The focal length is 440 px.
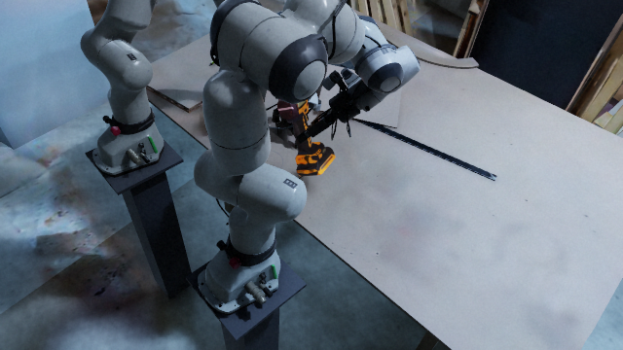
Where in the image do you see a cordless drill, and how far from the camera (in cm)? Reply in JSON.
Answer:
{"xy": [313, 161], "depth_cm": 119.0}

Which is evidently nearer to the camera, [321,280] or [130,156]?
[130,156]

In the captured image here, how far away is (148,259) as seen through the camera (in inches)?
74.42

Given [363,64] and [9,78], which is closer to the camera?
[363,64]

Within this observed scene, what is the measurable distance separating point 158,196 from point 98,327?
0.79 m

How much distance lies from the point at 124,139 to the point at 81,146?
1372 millimetres

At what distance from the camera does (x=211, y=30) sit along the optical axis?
0.71 meters

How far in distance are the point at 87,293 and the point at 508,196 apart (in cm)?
184.6

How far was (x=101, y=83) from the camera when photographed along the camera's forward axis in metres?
2.67

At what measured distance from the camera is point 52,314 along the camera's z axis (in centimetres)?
193.5

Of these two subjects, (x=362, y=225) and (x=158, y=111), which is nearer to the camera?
(x=362, y=225)

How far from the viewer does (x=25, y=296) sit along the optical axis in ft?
6.51

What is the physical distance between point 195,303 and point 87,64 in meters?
1.54

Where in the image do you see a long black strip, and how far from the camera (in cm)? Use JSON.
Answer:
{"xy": [401, 137], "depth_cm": 163.0}

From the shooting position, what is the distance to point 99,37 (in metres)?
1.18

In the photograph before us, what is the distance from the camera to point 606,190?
60.02 inches

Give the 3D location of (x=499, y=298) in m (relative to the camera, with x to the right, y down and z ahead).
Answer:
(0.521, 0.343, 1.207)

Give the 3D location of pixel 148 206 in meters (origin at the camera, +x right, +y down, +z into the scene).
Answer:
(-0.578, 0.112, 1.546)

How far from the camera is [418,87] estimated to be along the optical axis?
186.5 cm
